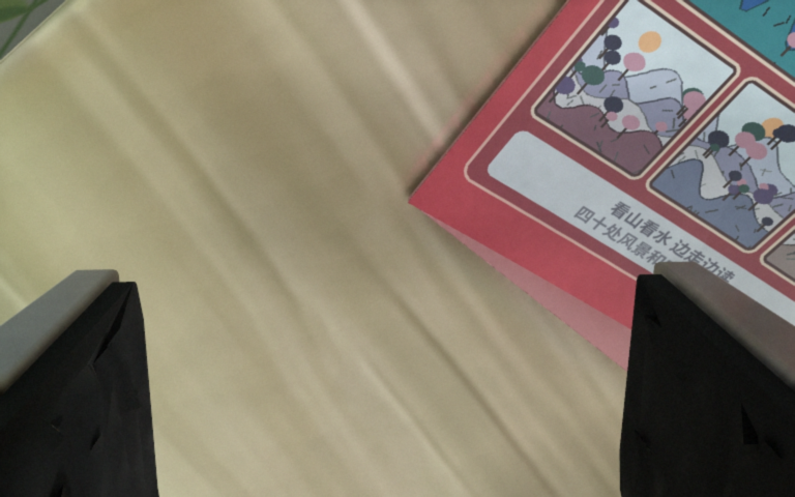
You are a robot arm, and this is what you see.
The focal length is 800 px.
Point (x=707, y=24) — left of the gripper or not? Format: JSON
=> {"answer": false}
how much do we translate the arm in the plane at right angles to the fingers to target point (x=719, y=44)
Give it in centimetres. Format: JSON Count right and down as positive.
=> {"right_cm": 9.3, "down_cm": -2.8}
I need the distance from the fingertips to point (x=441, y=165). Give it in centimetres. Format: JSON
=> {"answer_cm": 16.0}
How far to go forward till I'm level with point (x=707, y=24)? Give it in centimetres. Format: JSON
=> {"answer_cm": 14.8}
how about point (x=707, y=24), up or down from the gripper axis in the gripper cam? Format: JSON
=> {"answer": "up"}
